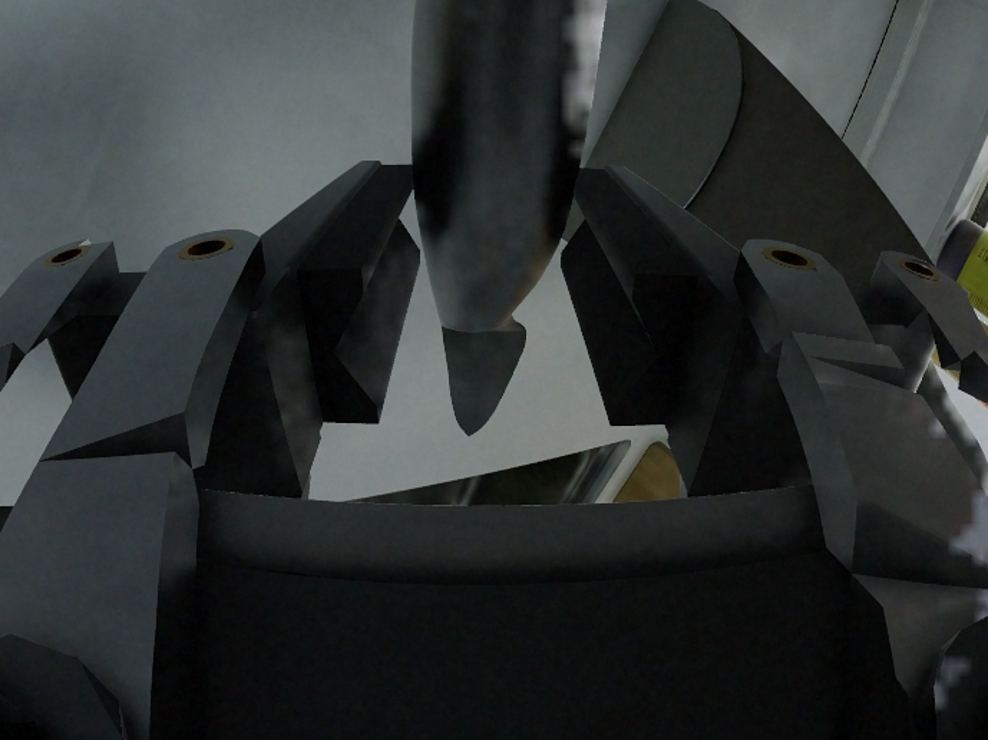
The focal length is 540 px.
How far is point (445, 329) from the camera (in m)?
0.152
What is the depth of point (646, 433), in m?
0.615
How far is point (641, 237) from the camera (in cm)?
6.9
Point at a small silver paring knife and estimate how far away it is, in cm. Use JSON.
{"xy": [521, 3], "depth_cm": 6.1}
